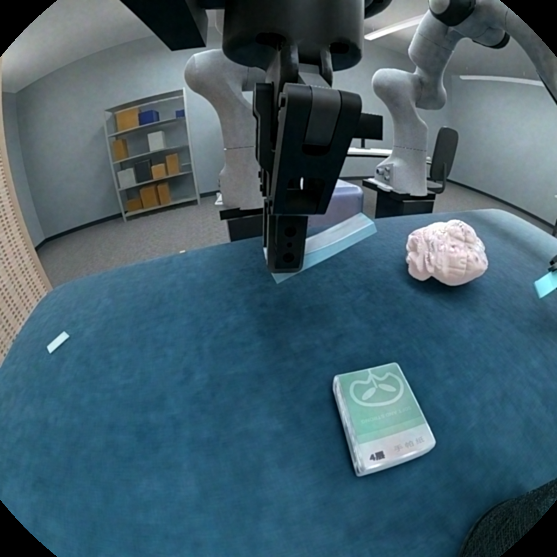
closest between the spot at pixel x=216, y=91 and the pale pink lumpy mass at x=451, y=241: The pale pink lumpy mass at x=451, y=241
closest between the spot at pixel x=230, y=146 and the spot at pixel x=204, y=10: The spot at pixel x=204, y=10
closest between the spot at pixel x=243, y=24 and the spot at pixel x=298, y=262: The spot at pixel x=243, y=24
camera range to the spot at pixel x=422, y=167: 23 inches
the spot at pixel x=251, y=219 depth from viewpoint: 21 inches
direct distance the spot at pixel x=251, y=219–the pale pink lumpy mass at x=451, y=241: 16 inches
